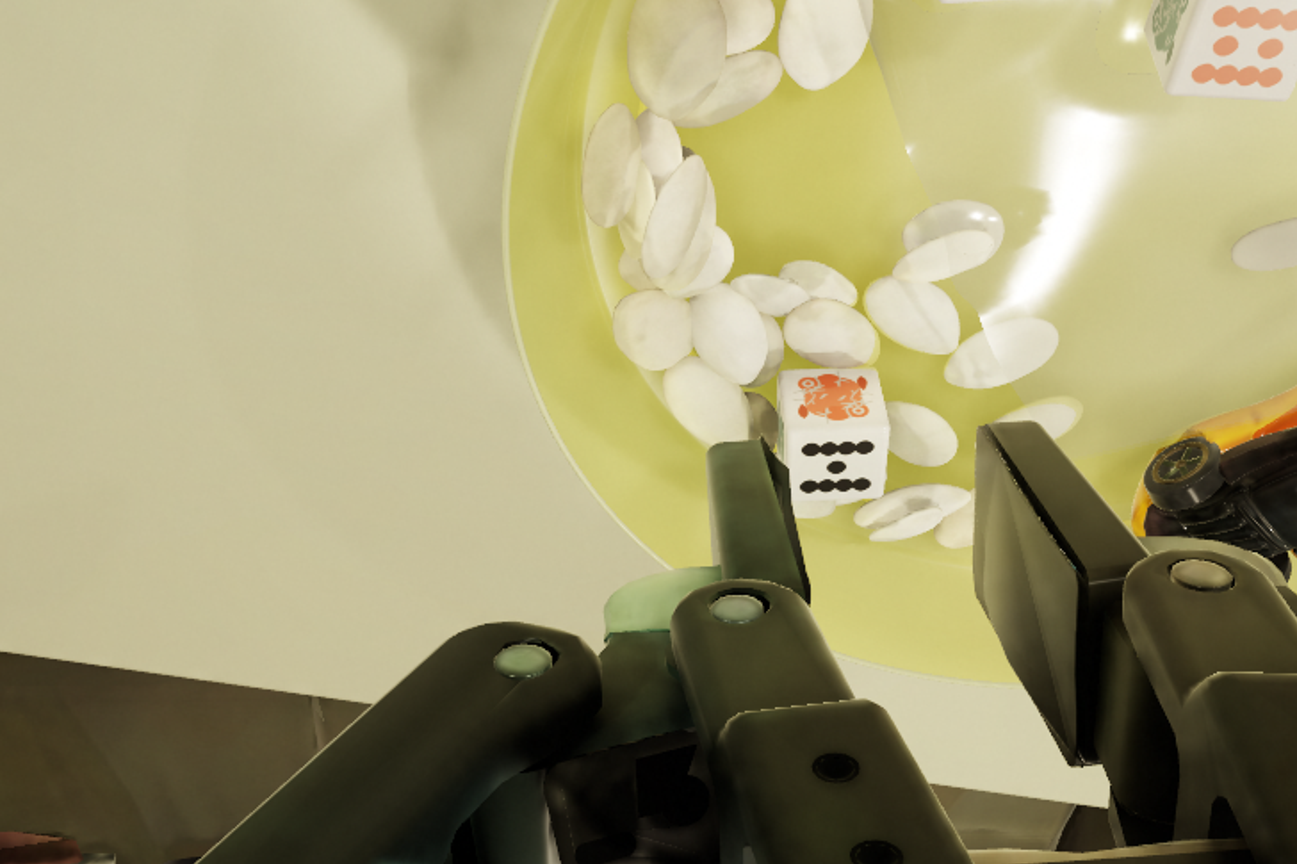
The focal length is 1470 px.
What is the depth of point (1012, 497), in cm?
15.1
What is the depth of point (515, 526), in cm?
26.3
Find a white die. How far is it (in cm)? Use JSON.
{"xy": [823, 446], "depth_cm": 22.6}
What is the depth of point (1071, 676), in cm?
13.6
